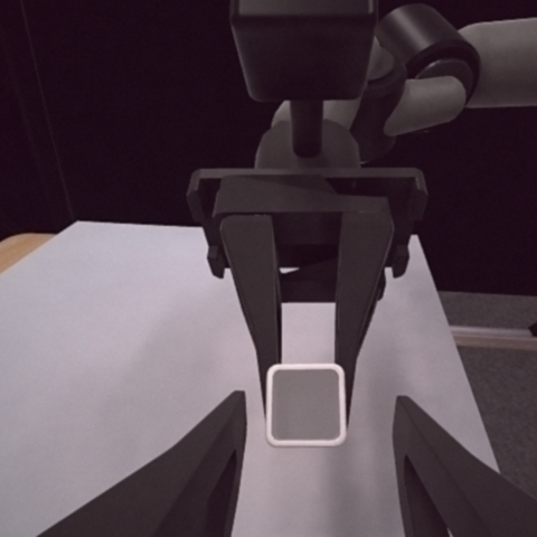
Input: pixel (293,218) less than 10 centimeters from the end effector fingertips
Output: Yes.
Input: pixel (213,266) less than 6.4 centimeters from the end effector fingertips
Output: No.
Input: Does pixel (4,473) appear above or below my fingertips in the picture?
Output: Below.
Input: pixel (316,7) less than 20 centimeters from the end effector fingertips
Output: Yes.
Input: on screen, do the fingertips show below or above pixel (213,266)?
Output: Below.
